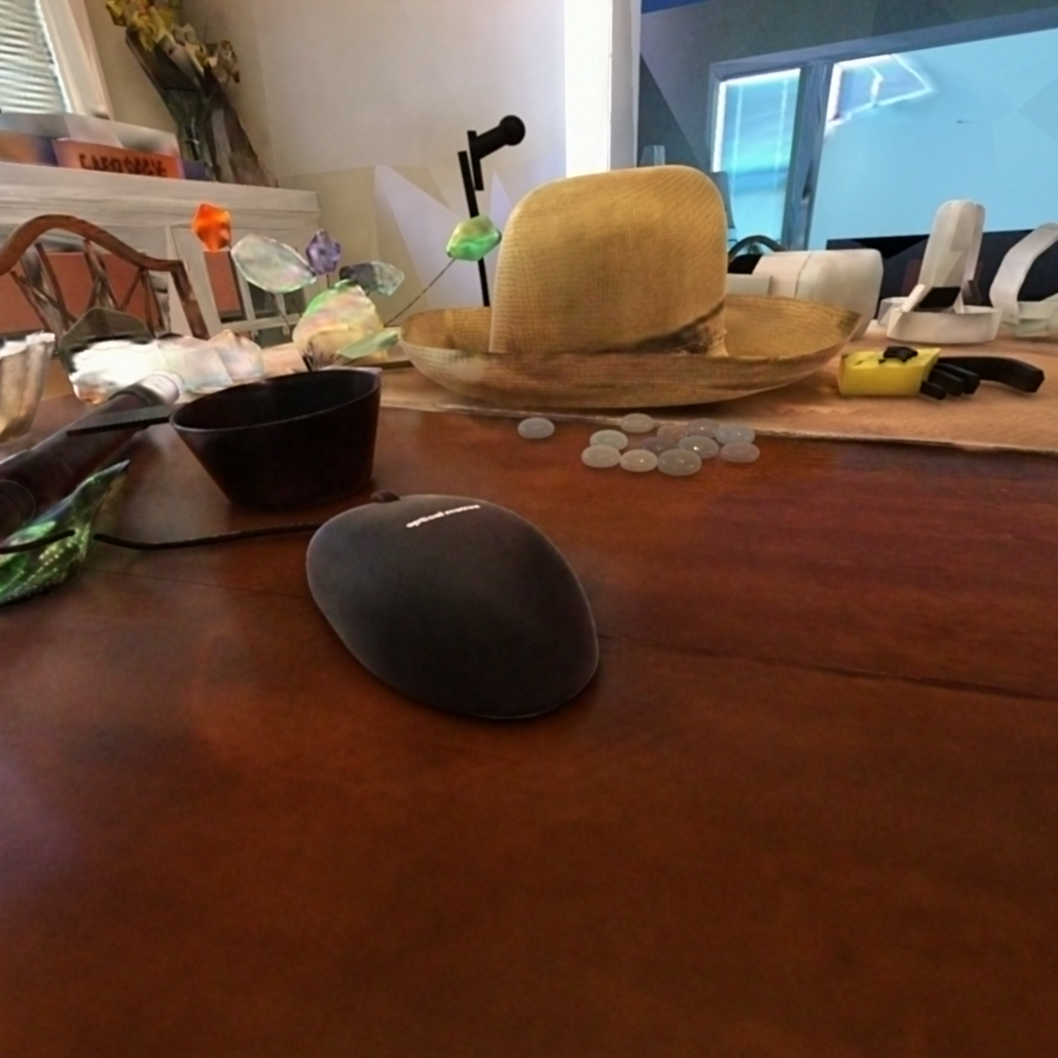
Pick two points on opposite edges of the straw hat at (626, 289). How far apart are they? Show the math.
Real span ≈ 15.6 cm
Endpoints: (616, 170), (637, 406)
Span in the image = sqrt((637 - 616)^2 + (406 - 170)^2) = 237 px
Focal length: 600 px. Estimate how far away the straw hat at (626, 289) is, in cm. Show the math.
Distance = focal length * real span / span in the image = 600 * 15.6 / 237 = 39.5 cm
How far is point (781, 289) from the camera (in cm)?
55.9
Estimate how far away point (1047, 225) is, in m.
0.551
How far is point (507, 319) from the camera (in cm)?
43.2
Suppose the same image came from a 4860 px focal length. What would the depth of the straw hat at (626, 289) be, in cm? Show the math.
Distance = focal length * real span / span in the image = 4860 * 15.6 / 237 = 319.9 cm
